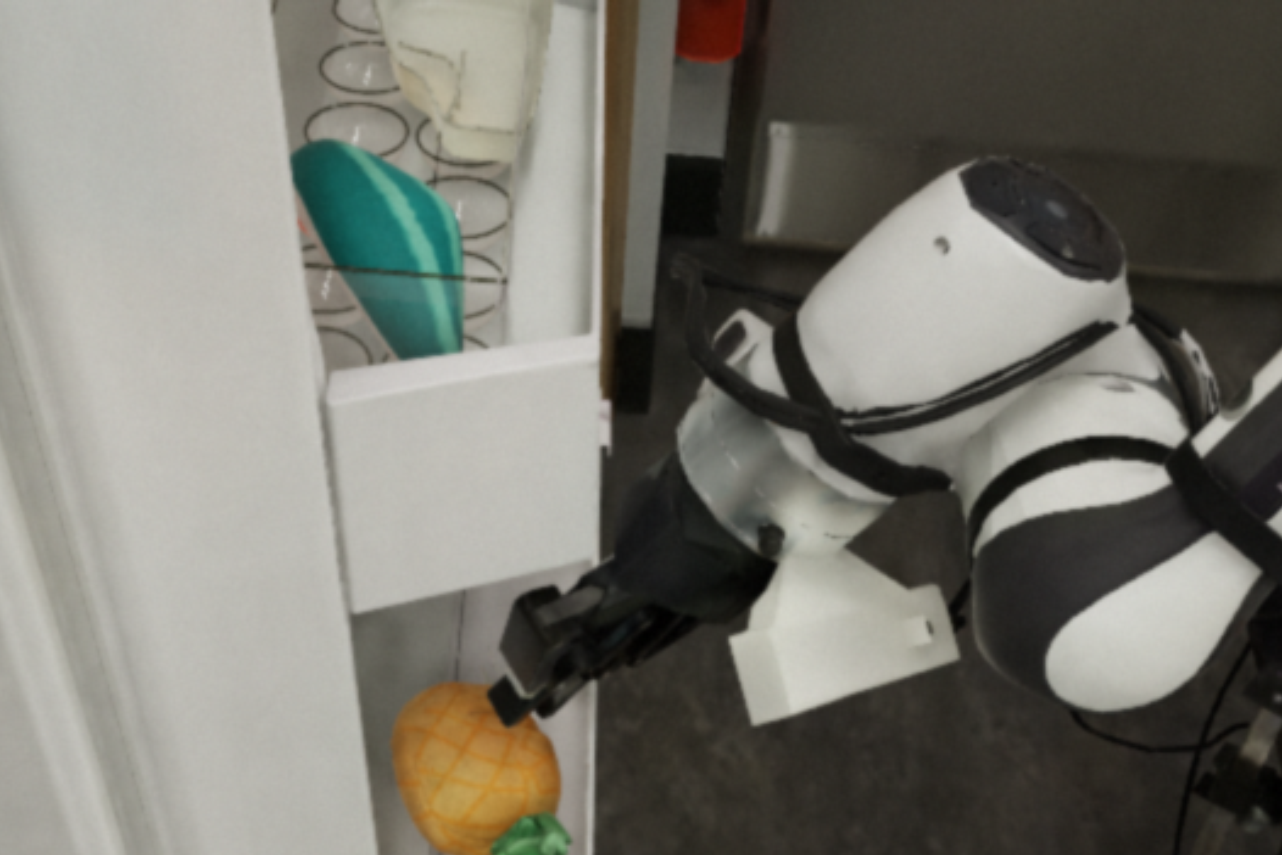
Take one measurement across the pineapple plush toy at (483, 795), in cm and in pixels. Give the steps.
Physical size: about 7.7 cm
Endpoints: (416, 829), (558, 759)
Size in pixels = sqrt((558 - 416)^2 + (829 - 759)^2) = 158 px
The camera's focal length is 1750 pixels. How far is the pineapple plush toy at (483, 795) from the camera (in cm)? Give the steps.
Distance from the camera = focal length * physical size / size in pixels = 1750 * 7.7 / 158 = 85.3 cm
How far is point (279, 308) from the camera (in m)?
0.49
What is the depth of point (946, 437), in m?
0.68
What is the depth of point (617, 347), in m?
2.31
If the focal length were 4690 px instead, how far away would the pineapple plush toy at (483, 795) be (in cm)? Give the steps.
Distance from the camera = focal length * physical size / size in pixels = 4690 * 7.7 / 158 = 228.6 cm
